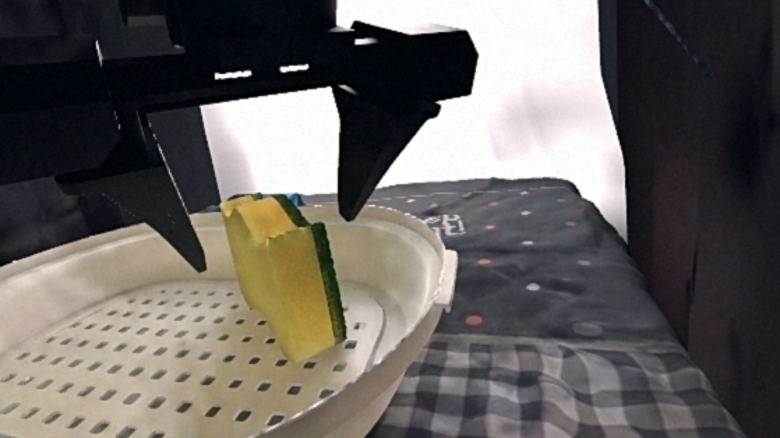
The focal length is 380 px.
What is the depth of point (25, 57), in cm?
10.2
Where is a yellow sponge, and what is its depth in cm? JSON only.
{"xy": [258, 232], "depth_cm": 18.8}
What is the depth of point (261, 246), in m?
0.18
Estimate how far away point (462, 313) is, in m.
0.22
